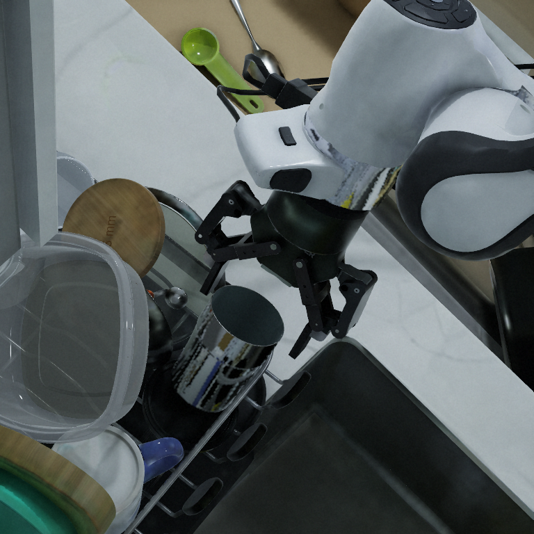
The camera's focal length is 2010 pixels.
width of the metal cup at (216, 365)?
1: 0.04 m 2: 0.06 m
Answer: 2: 0.06 m
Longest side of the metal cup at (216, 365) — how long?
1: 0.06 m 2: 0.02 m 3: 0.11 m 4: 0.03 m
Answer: 3: 0.11 m
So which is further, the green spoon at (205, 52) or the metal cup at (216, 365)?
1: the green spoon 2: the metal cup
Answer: 1: the green spoon
